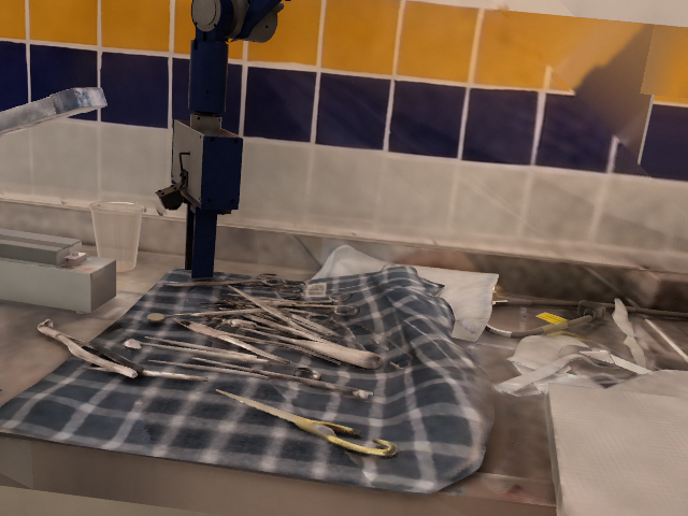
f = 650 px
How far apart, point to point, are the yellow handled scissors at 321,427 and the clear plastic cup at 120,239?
~458mm.
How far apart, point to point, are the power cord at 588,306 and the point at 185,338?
~531mm.
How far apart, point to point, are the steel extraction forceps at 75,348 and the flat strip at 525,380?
~448mm.
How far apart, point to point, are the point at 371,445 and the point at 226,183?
~350mm.
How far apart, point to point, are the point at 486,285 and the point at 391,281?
~124mm.
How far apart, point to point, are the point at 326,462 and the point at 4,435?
~245mm.
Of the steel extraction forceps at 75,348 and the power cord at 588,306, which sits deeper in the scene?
The power cord.
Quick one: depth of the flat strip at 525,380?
~663mm.
